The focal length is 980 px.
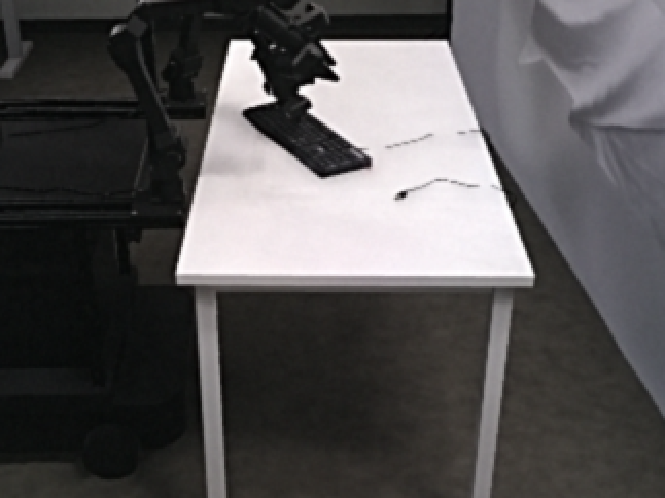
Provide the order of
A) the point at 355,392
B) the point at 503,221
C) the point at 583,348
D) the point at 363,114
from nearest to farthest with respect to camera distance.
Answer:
1. the point at 503,221
2. the point at 363,114
3. the point at 355,392
4. the point at 583,348

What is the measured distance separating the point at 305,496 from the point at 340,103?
103.2 cm

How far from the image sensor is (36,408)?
7.849 ft

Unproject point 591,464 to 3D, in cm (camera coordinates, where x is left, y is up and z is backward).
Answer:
(-65.8, -54.5, -257.1)

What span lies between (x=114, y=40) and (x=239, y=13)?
0.255 metres

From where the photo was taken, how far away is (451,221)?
6.922 ft

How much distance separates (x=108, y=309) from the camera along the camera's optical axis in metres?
2.605

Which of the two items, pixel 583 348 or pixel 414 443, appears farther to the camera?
pixel 583 348

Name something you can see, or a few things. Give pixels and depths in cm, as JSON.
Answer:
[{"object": "black keyboard", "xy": [313, 132], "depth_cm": 244.2}]

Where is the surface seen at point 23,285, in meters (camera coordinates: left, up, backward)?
(0.738, -0.085, -2.330)

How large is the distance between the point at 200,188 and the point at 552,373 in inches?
49.12

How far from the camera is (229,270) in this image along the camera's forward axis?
1924mm

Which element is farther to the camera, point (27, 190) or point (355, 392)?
point (355, 392)

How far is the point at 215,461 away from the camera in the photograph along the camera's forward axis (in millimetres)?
2193

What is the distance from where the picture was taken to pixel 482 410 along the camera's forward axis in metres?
2.128

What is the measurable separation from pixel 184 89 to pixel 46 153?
413mm

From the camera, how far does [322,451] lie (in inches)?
101.88

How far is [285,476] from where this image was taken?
8.226 feet
